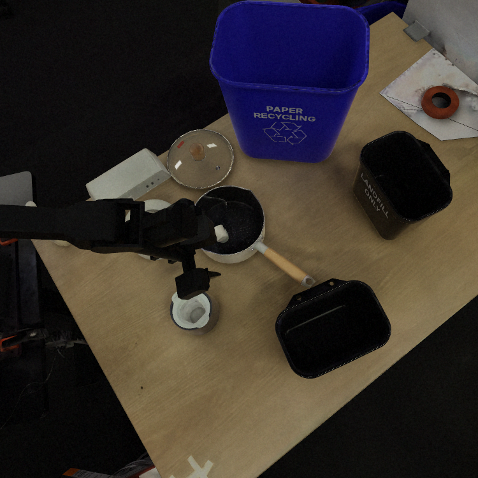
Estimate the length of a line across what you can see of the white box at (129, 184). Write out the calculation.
Actual size ~ 9.2 cm
Opposite edges: (117, 164), (138, 198)
Size in the image = sqrt((138 - 117)**2 + (198 - 164)**2) = 40 px
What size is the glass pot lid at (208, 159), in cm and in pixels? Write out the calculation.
Actual size ~ 16.8 cm
Opposite edges: (167, 159), (233, 159)
Size in the image = 233 - 167 = 66 px
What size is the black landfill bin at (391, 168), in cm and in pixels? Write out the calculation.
Actual size ~ 19.7 cm
Opposite edges: (374, 140), (425, 221)
Size in the image = sqrt((425 - 374)**2 + (221 - 140)**2) = 96 px
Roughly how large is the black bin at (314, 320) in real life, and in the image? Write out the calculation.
Actual size ~ 19.3 cm
Opposite edges: (281, 347), (379, 302)
Size in the image = sqrt((379 - 281)**2 + (347 - 302)**2) = 108 px
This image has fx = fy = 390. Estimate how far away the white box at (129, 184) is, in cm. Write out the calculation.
Distance = focal length * actual size / size in the image = 390 * 9.2 / 40 = 89.7 cm
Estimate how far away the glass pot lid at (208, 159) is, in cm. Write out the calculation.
Distance = focal length * actual size / size in the image = 390 * 16.8 / 66 = 99.3 cm
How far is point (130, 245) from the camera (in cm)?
57.3
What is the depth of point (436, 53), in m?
1.07
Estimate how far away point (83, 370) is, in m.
1.45
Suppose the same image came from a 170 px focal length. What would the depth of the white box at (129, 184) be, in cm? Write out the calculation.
Distance = focal length * actual size / size in the image = 170 * 9.2 / 40 = 39.1 cm
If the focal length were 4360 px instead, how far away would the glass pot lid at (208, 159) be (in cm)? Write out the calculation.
Distance = focal length * actual size / size in the image = 4360 * 16.8 / 66 = 1109.8 cm
